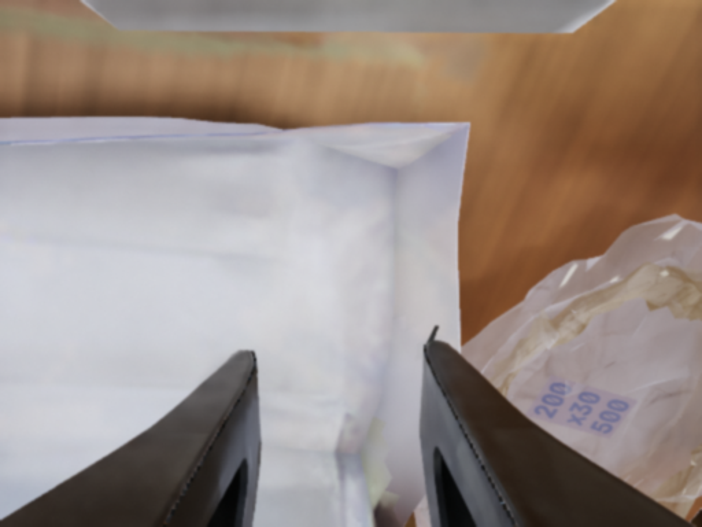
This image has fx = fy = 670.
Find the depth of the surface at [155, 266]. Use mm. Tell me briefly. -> Looks like 203 mm.
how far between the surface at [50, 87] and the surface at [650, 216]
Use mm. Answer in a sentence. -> My estimate is 182 mm.
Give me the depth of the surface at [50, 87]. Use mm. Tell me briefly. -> Roughly 185 mm.
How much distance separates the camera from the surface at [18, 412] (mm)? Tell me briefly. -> Looks like 224 mm.
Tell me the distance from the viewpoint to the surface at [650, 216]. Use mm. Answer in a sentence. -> That's 210 mm.
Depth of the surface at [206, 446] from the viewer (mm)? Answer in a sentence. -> That's 75 mm.
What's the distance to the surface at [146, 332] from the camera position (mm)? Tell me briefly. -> Roughly 214 mm from the viewpoint.
